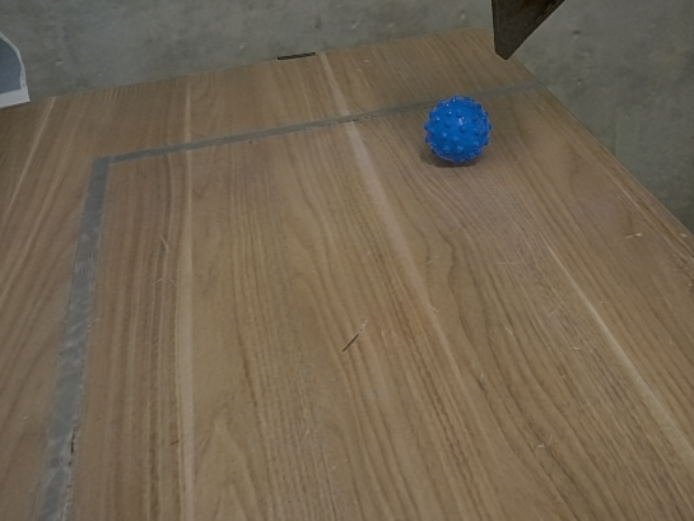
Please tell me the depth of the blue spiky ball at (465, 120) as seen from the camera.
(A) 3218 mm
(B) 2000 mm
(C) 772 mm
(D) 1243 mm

C

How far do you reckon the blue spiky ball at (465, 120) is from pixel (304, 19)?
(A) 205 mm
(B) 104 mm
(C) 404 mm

C

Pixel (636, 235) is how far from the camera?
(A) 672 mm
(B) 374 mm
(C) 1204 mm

A

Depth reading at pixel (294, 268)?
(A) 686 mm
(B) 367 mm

A

